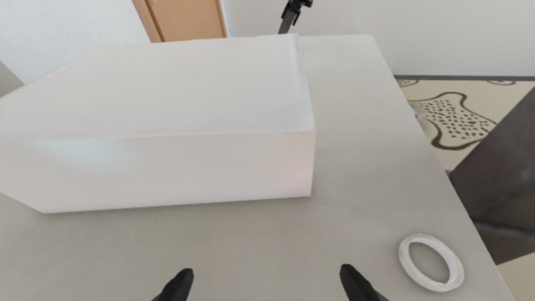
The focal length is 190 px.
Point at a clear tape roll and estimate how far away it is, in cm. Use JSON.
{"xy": [450, 258], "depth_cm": 17.4}
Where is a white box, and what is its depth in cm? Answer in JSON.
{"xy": [102, 129], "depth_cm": 16.3}
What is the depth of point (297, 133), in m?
0.15
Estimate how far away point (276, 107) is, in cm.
17.1
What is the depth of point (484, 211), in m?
0.28
